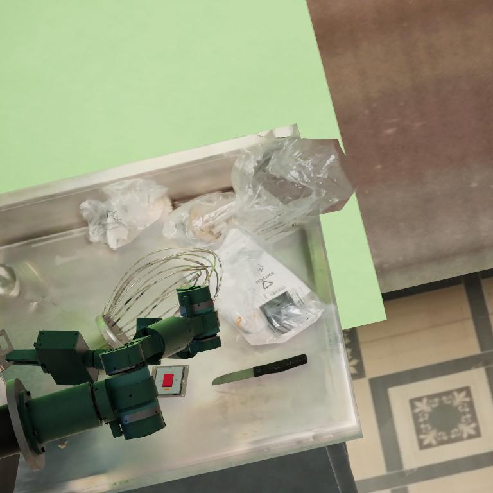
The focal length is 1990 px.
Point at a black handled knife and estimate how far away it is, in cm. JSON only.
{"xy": [299, 358], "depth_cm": 424.9}
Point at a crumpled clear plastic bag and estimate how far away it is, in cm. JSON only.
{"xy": [308, 176], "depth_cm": 442.8}
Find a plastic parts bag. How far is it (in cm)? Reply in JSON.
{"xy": [255, 278], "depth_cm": 441.4}
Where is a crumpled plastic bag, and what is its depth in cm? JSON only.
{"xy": [142, 201], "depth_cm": 454.2}
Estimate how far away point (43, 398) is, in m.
3.482
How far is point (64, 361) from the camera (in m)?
4.069
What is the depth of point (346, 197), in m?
4.464
